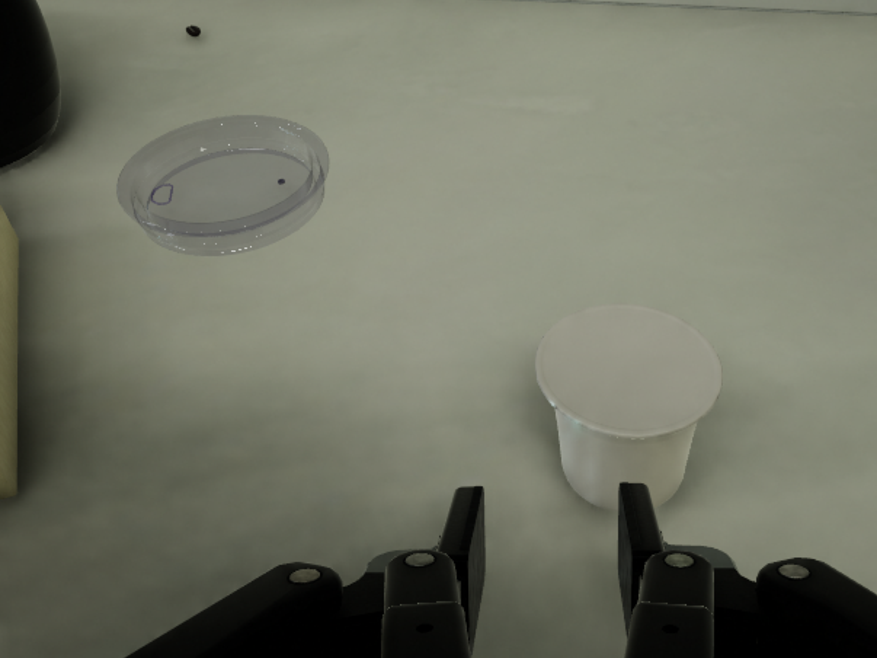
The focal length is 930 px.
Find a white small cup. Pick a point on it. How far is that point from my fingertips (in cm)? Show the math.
Where the fingertips would meet: at (551, 527), depth ~ 20.5 cm
White small cup: at (623, 364), depth ~ 25.0 cm
Forward = object depth - fingertip depth = 25.0 - 20.5 = 4.5 cm
Right of the fingertips ~ 1.9 cm
Down from the fingertips ~ -3.5 cm
Distance = sqrt(forward**2 + right**2 + down**2) = sqrt(4.5**2 + 1.9**2 + (-3.5)**2) = 6.0 cm
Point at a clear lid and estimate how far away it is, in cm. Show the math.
Position in the image: (224, 171)
Edge pixels: (116, 185), (324, 185)
Apparent size = 324 - 116 = 208 px
Real size ~ 8.0 cm
Distance = focal length * real size / apparent size = 930 * 8.0 / 208 = 35.8 cm
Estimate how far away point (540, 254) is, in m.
0.356
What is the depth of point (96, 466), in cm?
28.3
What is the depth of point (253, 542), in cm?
26.4
